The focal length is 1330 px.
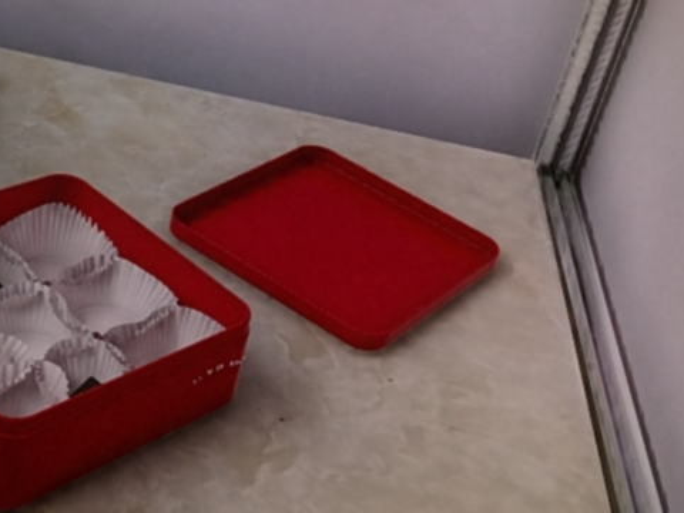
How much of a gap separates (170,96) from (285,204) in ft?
0.568

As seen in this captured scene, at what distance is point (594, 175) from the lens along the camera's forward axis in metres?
1.158

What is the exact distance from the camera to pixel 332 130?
1.120m

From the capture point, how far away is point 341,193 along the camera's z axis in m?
1.034

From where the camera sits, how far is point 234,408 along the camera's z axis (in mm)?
792

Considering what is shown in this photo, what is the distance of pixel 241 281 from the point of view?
2.964 ft

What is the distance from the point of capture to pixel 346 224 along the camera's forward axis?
3.272 feet

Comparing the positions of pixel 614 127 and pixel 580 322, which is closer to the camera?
pixel 580 322

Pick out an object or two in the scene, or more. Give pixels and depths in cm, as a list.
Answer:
- white paper cup [36,240]: 85.6 cm
- red square box lid [282,244]: 95.4 cm

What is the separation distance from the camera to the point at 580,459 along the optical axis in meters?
0.828

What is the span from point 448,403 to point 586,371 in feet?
0.473

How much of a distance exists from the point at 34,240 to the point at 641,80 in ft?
1.691

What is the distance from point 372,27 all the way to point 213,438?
509 mm

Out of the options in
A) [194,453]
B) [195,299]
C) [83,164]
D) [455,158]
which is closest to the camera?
[194,453]

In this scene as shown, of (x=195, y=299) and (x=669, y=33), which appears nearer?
(x=195, y=299)

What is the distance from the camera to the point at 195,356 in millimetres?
738

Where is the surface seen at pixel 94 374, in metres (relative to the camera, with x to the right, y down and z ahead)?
(-0.144, 0.068, 0.769)

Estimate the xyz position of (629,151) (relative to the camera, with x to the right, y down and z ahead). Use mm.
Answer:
(232, -85, 1078)
